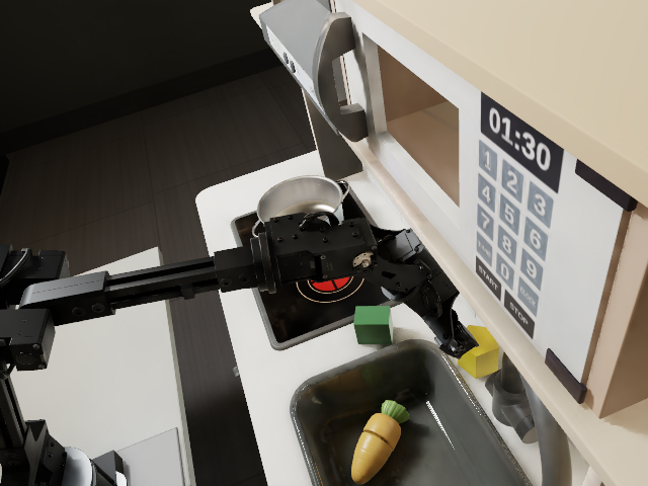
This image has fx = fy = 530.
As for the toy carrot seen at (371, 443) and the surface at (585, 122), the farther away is the toy carrot seen at (371, 443).
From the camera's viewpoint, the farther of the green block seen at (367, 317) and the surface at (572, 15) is the green block seen at (367, 317).
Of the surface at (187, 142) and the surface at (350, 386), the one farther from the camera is the surface at (187, 142).
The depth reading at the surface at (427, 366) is 59 cm.
